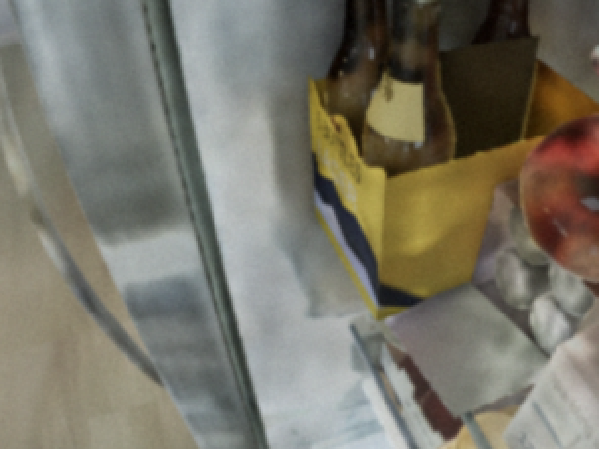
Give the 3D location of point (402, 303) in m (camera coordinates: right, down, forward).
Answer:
(0.076, 0.059, 0.389)

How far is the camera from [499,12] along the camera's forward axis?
35.2cm

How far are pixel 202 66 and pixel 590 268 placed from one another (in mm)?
274

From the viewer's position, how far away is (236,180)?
427mm

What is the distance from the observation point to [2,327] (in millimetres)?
1731

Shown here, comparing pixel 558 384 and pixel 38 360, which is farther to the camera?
pixel 38 360

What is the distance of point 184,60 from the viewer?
1.134 feet

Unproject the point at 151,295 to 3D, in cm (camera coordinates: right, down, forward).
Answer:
(-15.2, 7.4, 53.1)

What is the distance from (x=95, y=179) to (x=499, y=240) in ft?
1.059

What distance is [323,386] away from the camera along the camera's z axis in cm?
70.8

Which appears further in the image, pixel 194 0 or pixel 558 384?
pixel 194 0

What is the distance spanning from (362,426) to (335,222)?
0.561 m

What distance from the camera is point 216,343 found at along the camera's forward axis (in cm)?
62.1

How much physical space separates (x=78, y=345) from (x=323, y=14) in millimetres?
1636

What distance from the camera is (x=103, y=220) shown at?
0.448 m

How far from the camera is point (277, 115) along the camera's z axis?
1.293ft

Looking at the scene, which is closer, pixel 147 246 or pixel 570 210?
pixel 570 210
